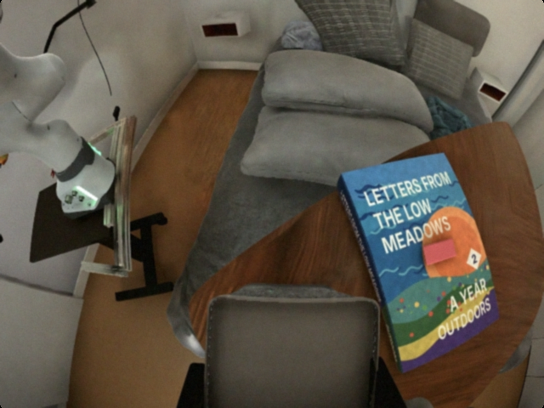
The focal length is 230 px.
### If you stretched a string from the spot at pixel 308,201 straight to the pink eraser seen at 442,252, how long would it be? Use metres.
Approx. 0.597 m.

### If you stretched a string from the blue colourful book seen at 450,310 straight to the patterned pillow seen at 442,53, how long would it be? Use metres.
Approx. 1.514 m.

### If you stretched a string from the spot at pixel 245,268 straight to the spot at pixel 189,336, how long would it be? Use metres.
Approx. 0.558 m.

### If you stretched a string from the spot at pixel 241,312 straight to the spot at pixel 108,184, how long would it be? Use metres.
Approx. 0.621 m.

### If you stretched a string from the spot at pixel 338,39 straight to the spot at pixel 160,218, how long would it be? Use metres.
Approx. 1.413 m.

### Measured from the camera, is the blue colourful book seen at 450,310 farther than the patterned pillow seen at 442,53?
No.

